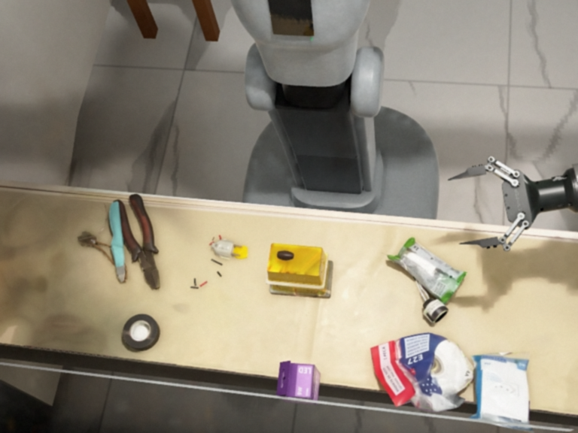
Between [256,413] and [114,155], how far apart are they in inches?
39.80

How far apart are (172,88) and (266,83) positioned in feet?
4.116

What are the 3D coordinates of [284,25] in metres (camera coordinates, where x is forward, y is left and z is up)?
(1.285, 0.008, 0.317)

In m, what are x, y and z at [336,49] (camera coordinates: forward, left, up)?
(1.359, -0.084, 0.292)

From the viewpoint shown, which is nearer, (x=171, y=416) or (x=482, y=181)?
(x=171, y=416)

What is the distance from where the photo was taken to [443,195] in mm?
2434

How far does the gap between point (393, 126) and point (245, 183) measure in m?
0.458

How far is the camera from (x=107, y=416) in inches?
88.98

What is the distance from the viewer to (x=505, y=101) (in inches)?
100.43

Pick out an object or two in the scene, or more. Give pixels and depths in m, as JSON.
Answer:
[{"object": "yellow junction box", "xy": [288, 264], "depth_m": 1.376}, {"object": "large dark red handled pliers", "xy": [131, 241], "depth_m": 1.525}, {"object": "purple bulb carton", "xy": [300, 374], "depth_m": 1.287}, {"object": "black tape roll", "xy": [147, 330], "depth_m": 1.459}]

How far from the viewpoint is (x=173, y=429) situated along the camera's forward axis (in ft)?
7.287

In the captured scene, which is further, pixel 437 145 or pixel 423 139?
pixel 437 145

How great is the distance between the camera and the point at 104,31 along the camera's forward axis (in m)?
2.873

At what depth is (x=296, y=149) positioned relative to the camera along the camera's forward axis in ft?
5.986

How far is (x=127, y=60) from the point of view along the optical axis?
9.200 feet

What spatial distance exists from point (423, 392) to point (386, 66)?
1.589 meters

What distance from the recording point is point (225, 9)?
2.852 meters

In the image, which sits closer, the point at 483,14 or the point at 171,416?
the point at 171,416
